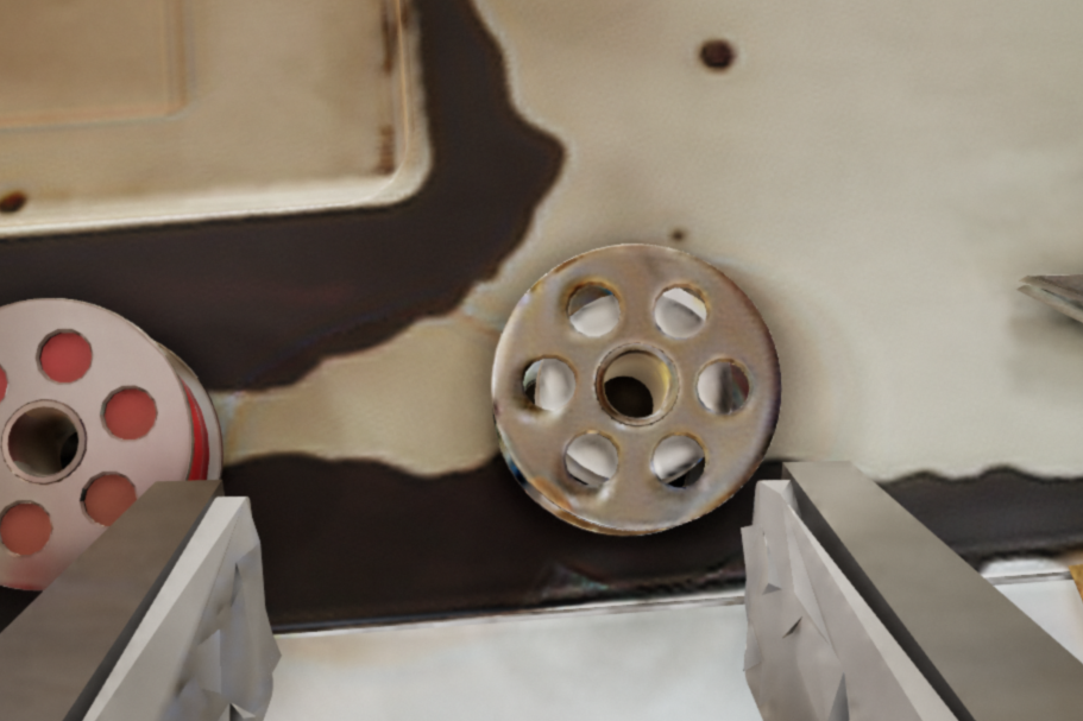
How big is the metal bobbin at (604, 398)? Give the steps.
Physical span ≈ 2.6 cm
Edge pixels: (497, 439), (771, 336)
Span in the image = √((771 - 497)² + (439 - 336)²) = 293 px
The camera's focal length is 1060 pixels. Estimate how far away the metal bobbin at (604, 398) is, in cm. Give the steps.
Distance from the camera = focal length × physical span / span in the image = 1060 × 2.6 / 293 = 9.4 cm
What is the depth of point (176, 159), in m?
0.115
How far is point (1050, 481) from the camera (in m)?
0.107
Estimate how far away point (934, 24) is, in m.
0.111
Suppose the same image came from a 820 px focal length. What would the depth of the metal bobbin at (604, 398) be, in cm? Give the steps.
Distance from the camera = focal length × physical span / span in the image = 820 × 2.6 / 293 = 7.3 cm
